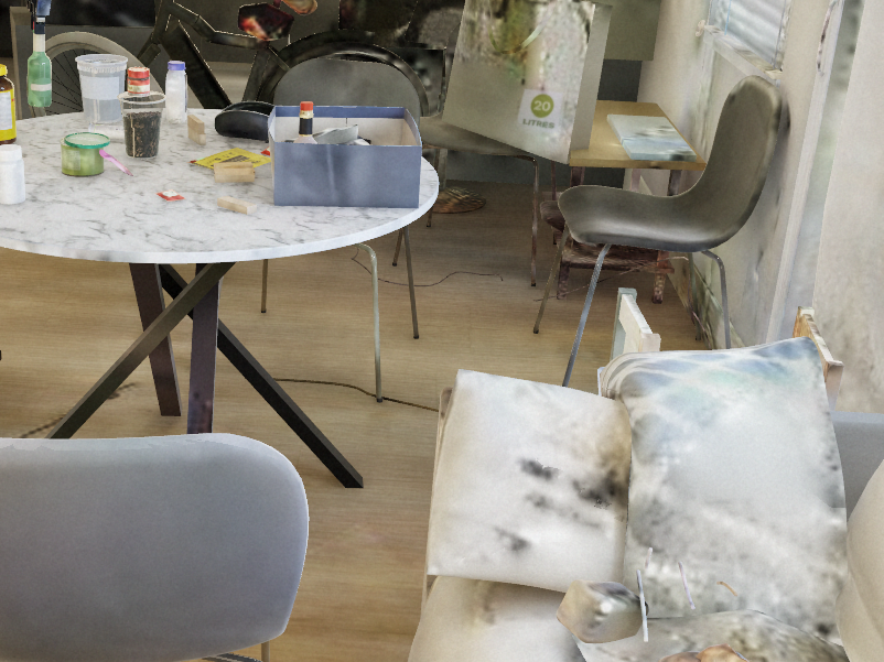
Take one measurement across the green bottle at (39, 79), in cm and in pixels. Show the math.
True size ≈ 14.9 cm
Edges: (39, 35), (39, 106)
Apparent size = 106 - 35 = 71 px
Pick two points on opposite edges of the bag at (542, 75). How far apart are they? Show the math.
True size ≈ 47.1 cm
Edges: (454, 58), (598, 86)
Apparent size = √((598 - 454)² + (86 - 58)²) = 147 px
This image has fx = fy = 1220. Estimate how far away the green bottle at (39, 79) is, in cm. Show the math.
Distance from the camera = focal length × true size / apparent size = 1220 × 14.9 / 71 = 256.0 cm
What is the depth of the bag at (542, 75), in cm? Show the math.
Distance from the camera = focal length × true size / apparent size = 1220 × 47.1 / 147 = 390.9 cm
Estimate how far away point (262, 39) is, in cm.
445.0
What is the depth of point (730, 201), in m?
3.166
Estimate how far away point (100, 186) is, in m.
2.300
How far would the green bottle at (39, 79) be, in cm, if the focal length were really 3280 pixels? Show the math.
Distance from the camera = focal length × true size / apparent size = 3280 × 14.9 / 71 = 688.3 cm
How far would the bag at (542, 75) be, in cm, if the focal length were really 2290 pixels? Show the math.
Distance from the camera = focal length × true size / apparent size = 2290 × 47.1 / 147 = 733.7 cm
